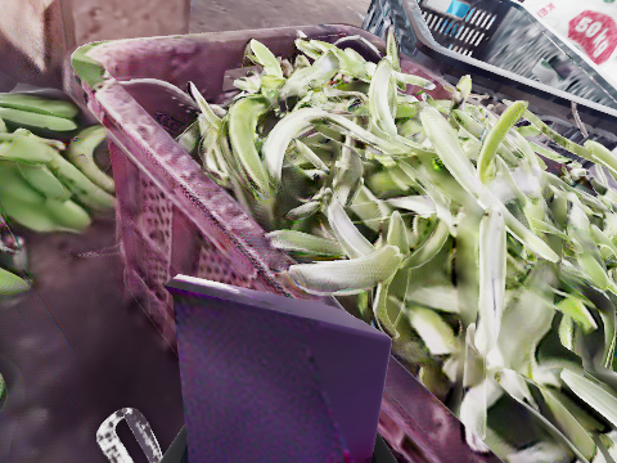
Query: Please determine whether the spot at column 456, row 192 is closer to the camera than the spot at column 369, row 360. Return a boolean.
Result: False
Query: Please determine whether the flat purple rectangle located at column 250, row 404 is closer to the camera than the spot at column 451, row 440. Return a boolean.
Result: True
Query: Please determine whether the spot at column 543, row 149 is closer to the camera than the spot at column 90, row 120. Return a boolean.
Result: True
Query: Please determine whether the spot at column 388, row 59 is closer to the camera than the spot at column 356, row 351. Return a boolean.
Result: False
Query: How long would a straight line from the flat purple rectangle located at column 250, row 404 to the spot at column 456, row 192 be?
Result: 7.5 inches.
